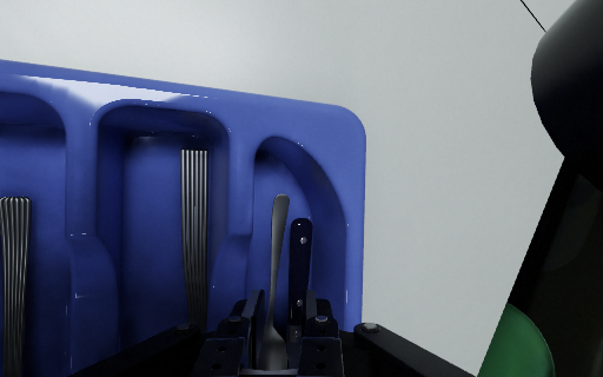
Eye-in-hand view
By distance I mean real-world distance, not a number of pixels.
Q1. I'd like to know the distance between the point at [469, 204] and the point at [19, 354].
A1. 31.3 centimeters.

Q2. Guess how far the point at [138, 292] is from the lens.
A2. 18.1 centimeters.

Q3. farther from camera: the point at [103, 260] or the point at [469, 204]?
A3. The point at [469, 204].

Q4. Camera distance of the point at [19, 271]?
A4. 15.7 centimeters.

